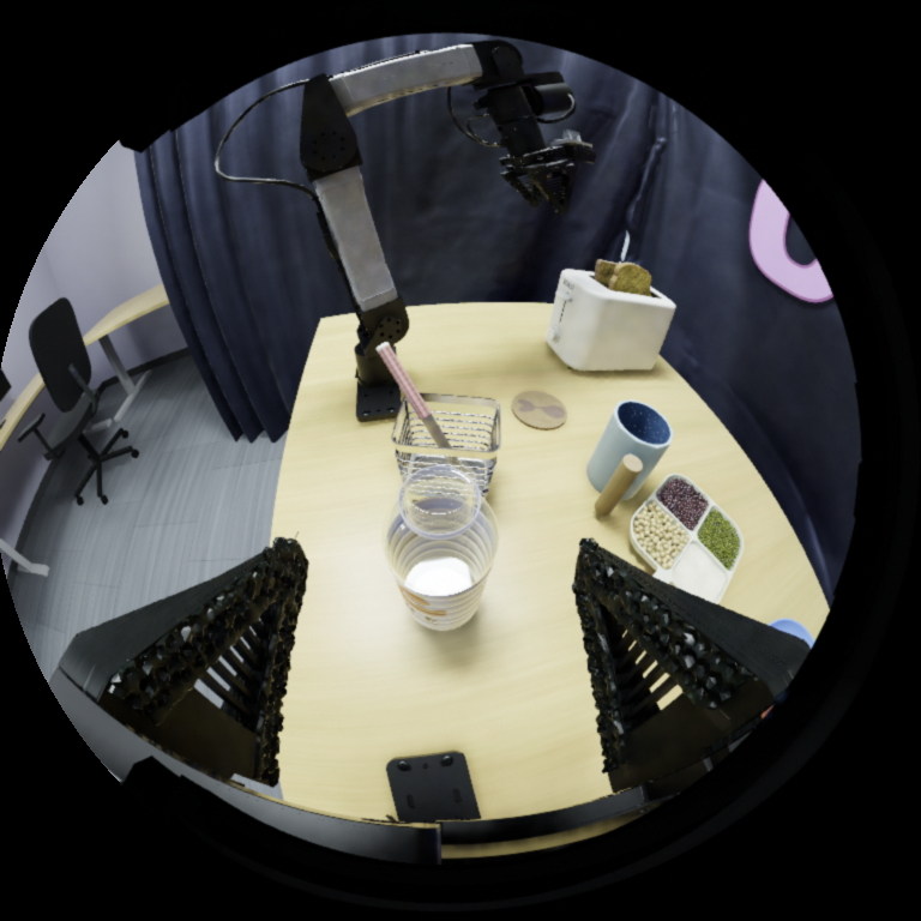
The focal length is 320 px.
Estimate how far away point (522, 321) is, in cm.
70.7
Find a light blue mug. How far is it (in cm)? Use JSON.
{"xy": [625, 450], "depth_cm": 33.3}
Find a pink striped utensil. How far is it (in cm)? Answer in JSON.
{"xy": [420, 411], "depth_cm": 34.0}
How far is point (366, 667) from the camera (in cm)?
25.6
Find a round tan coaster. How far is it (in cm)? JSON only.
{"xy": [527, 404], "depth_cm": 49.8}
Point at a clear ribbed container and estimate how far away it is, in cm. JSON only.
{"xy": [427, 527], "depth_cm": 15.2}
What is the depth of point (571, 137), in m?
0.29
